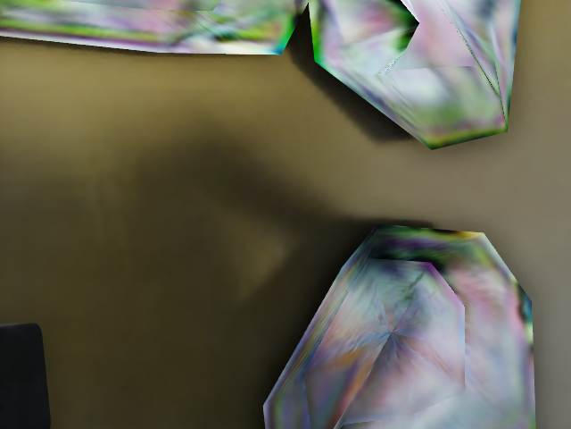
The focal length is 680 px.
<question>Give the depth of the surface at (359, 175) relative to the camera. Answer in millimeters.</question>
<answer>I'd say 133 mm.</answer>
<question>How far ahead, along the approach direction, is the surface at (171, 17) from the gripper fingers, in millimeters?</question>
<answer>Around 61 mm to go.</answer>
<question>Within 30 mm, is the end effector aimed at the surface at (359, 175)?</question>
<answer>yes</answer>
